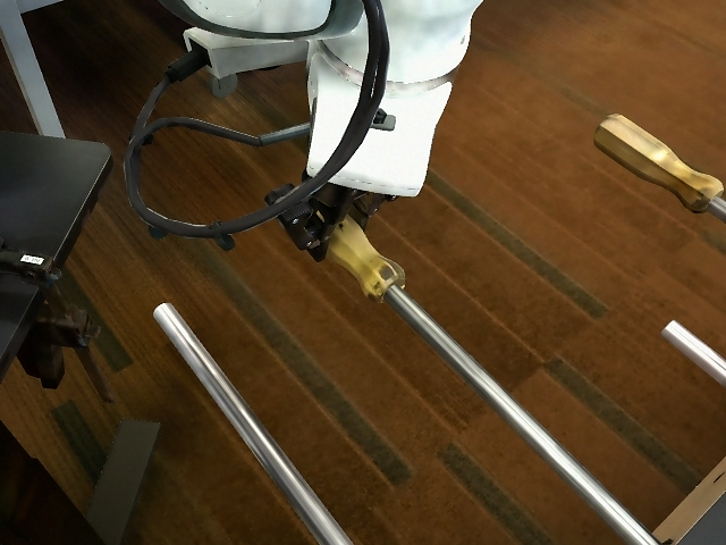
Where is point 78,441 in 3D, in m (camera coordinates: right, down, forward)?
(-0.543, 0.322, 1.299)

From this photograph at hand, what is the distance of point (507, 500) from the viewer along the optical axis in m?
1.273

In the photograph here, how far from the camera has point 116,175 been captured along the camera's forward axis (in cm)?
175.4

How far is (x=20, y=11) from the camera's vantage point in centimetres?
149.7

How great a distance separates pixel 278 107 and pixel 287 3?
1712 mm

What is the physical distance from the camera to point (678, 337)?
0.511m

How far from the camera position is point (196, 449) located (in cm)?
130.2

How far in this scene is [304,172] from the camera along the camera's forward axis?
46.5 cm

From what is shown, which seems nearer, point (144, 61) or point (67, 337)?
point (67, 337)

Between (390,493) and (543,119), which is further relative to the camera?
(543,119)

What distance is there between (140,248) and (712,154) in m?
1.586

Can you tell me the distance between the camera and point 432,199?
5.787ft

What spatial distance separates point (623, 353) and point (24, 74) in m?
1.504

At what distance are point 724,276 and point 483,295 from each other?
60.6cm

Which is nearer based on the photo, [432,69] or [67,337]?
[432,69]

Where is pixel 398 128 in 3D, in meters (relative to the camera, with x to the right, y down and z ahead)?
(0.019, -0.077, 0.367)

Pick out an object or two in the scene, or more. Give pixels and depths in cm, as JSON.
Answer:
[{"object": "rod", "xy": [379, 277], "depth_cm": 51.9}]

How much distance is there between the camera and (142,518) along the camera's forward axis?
1215 millimetres
